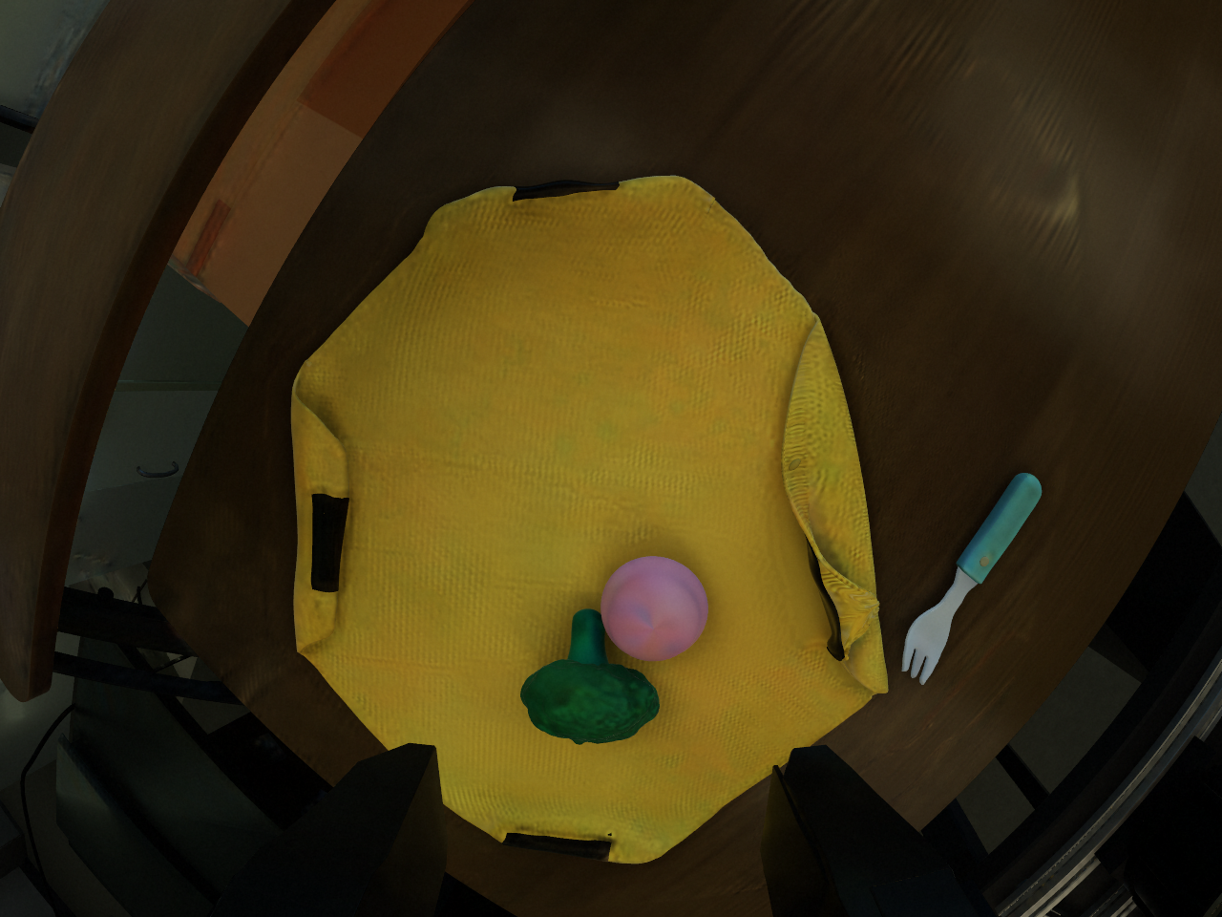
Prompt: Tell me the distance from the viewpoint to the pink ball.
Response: 21.0cm

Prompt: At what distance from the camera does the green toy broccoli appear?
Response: 20.6cm

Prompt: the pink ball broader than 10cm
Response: no

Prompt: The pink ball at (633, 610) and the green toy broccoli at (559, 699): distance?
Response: 4.4cm

